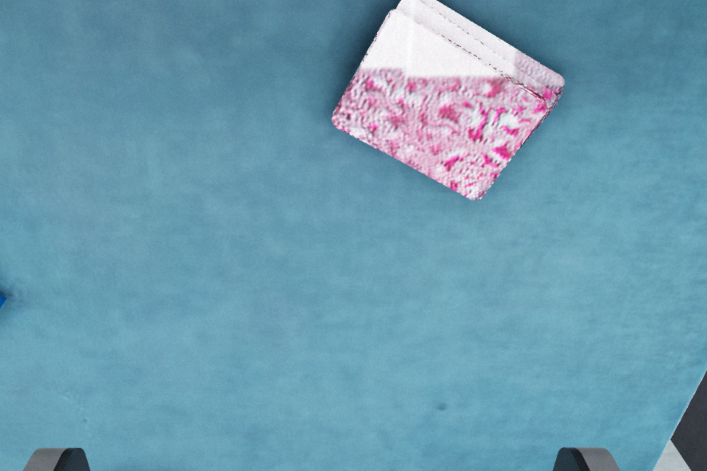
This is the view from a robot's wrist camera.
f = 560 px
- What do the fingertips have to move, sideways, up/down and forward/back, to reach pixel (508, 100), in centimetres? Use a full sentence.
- Go 8.8 centimetres to the right, 1.9 centimetres up and 19.0 centimetres forward.
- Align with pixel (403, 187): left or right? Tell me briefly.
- Pretty sure it's right.
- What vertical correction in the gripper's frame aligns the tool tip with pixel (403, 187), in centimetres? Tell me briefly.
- The gripper should go 3.3 centimetres down.
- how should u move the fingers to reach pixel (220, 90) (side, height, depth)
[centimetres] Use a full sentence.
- Head 5.0 centimetres to the left, 1.9 centimetres up and 20.8 centimetres forward.
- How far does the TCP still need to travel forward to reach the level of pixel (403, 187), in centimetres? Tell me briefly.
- Roughly 20.8 centimetres ahead of the tips.
